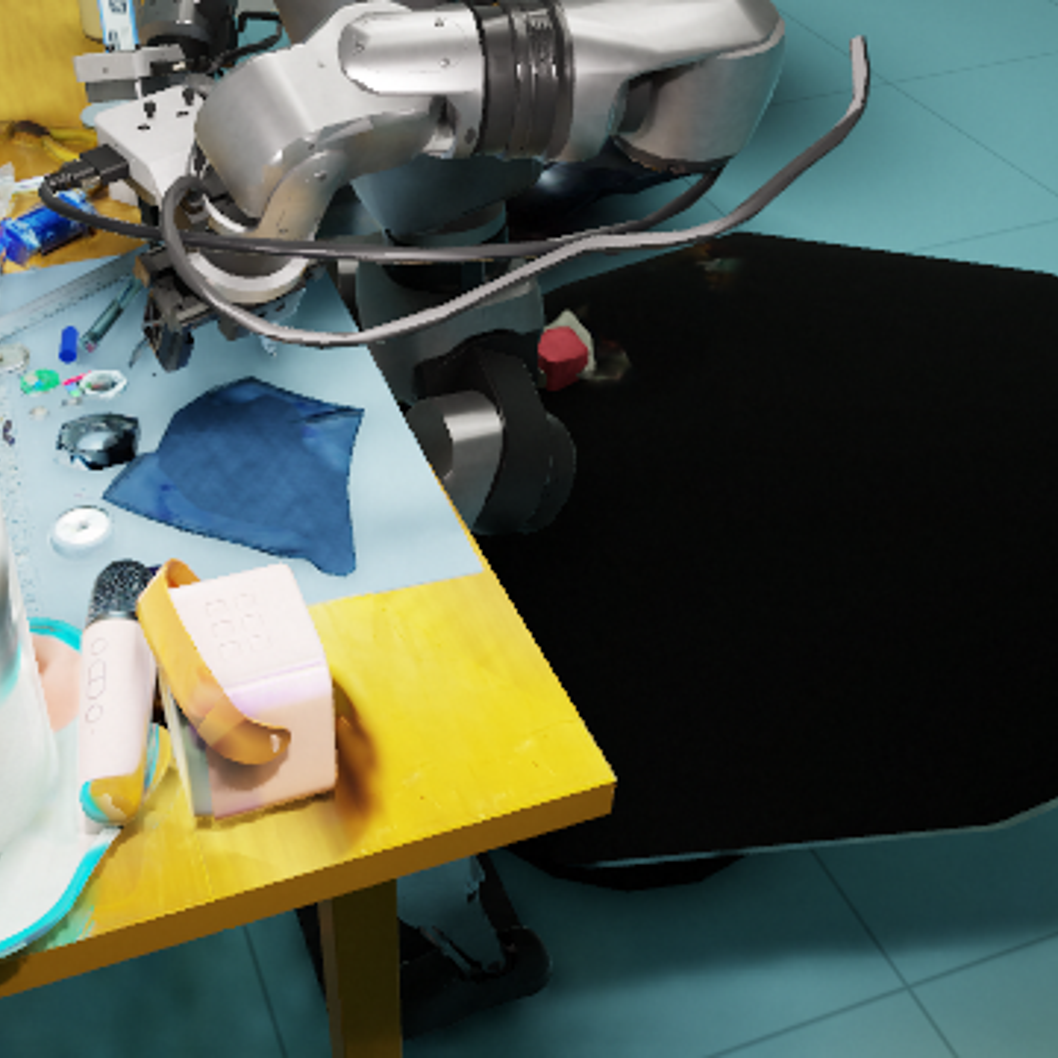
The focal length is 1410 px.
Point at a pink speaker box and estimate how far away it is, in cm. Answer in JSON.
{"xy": [248, 715], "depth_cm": 57.6}
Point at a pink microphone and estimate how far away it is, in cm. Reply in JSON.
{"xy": [124, 650], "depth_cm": 63.2}
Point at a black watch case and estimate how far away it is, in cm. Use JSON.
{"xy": [104, 448], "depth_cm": 81.9}
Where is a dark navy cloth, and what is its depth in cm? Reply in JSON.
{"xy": [239, 448], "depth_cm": 81.7}
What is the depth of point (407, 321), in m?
0.51
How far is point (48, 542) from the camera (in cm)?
76.5
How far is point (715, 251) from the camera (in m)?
1.58
